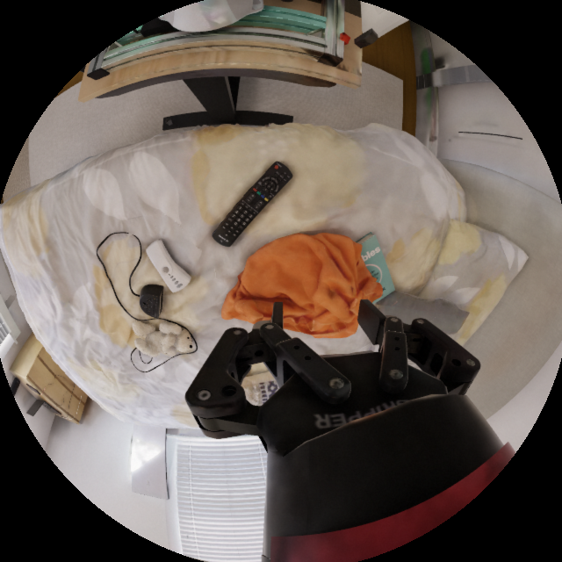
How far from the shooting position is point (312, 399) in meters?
0.065

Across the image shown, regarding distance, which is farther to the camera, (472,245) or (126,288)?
(472,245)

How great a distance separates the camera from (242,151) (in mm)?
330

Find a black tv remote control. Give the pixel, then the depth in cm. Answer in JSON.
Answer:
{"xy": [280, 178], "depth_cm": 36.3}

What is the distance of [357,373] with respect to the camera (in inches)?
3.00

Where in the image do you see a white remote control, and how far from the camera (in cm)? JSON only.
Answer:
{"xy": [177, 279], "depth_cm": 43.1}

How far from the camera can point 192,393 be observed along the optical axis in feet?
0.208

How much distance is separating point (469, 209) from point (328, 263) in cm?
76.9

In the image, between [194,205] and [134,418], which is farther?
[134,418]

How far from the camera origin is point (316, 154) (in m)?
0.355

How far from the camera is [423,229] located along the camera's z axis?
50.4cm

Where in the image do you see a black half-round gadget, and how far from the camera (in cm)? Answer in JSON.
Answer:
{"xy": [150, 296], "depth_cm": 43.5}

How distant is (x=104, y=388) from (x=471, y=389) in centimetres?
189.3

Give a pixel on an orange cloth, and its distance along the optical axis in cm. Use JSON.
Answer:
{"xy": [291, 265], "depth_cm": 41.3}

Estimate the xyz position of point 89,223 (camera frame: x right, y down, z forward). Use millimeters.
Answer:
(-462, -138, 311)

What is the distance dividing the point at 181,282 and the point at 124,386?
2.508ft

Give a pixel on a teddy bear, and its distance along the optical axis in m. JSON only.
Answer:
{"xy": [164, 345], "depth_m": 0.483}

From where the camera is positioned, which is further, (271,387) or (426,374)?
(271,387)

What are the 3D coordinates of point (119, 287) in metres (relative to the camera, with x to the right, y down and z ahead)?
(-0.450, 0.018, 0.435)

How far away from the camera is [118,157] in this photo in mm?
275

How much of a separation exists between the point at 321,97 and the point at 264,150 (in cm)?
88.5

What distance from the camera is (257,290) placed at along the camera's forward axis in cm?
42.5
